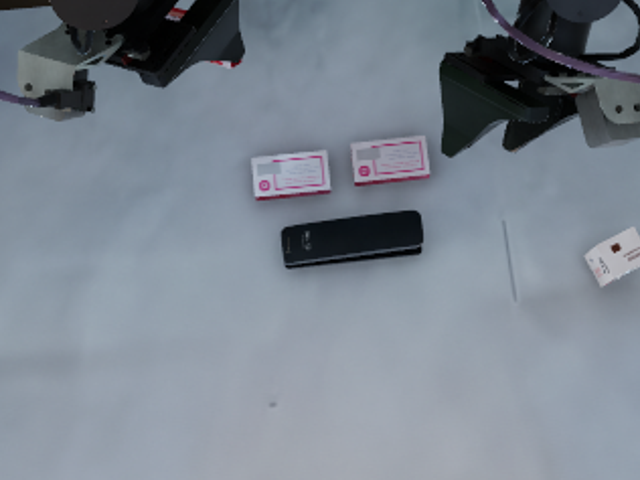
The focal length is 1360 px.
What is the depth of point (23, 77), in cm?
98.8
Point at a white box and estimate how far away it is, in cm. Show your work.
Location: (618, 256)
Edge pixels: (608, 239), (626, 273)
Apparent size = √((626 − 608)² + (273 − 239)²) = 38 px
Real size ≈ 3.2 cm
Depth = focal length × real size ÷ apparent size = 1360 × 3.2 ÷ 38 = 114.5 cm
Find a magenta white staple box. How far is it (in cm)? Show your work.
Location: (406, 165)
Edge pixels: (352, 165), (427, 156)
Apparent size = √((427 − 352)² + (165 − 156)²) = 76 px
Real size ≈ 6.6 cm
Depth = focal length × real size ÷ apparent size = 1360 × 6.6 ÷ 76 = 118.1 cm
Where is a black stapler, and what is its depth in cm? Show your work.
Location: (351, 235)
Edge pixels: (281, 247), (422, 231)
Apparent size = √((422 − 281)² + (247 − 231)²) = 142 px
Real size ≈ 12.2 cm
Depth = focal length × real size ÷ apparent size = 1360 × 12.2 ÷ 142 = 116.8 cm
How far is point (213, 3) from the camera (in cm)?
101.8
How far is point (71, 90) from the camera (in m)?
0.964
